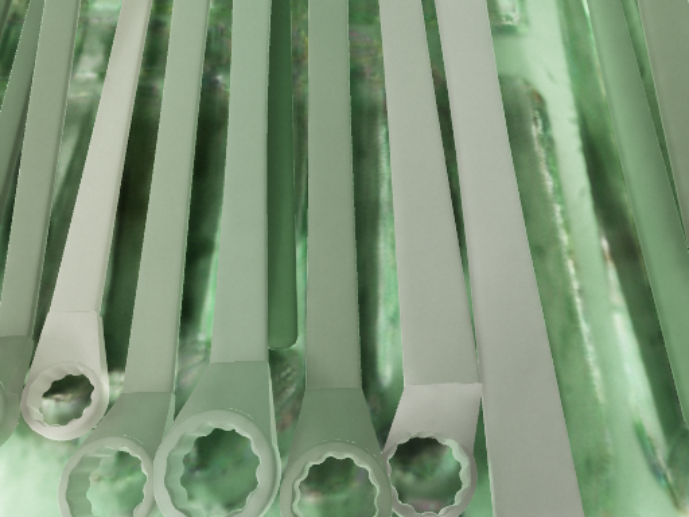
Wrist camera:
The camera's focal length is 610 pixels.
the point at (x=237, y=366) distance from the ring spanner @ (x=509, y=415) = 0.084 metres
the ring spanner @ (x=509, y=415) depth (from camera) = 0.165 metres
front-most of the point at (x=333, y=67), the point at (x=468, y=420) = the point at (x=468, y=420)
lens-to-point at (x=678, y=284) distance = 0.205 metres
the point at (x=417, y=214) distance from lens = 0.201 metres
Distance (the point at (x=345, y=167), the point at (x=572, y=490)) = 0.128 metres
